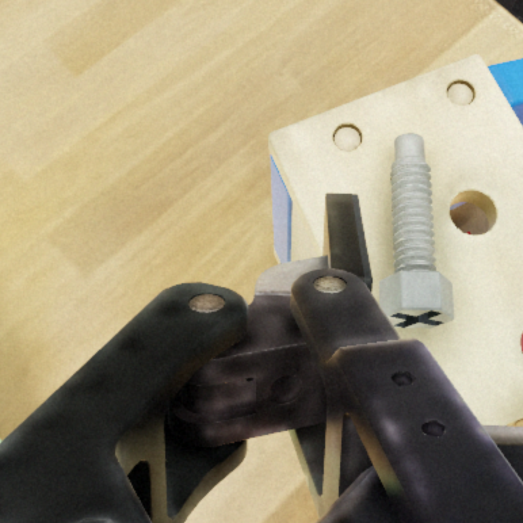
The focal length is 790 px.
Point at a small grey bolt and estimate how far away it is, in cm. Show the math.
Location: (409, 182)
Endpoints: (405, 134), (418, 327)
Size in pixels = sqrt((418 - 405)**2 + (327 - 134)**2) = 193 px
Actual size ~ 5.3 cm
Depth = focal length * actual size / size in pixels = 790 * 5.3 / 193 = 21.7 cm
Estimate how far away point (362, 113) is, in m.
0.232
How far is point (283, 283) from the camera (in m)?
0.132
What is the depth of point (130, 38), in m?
0.378
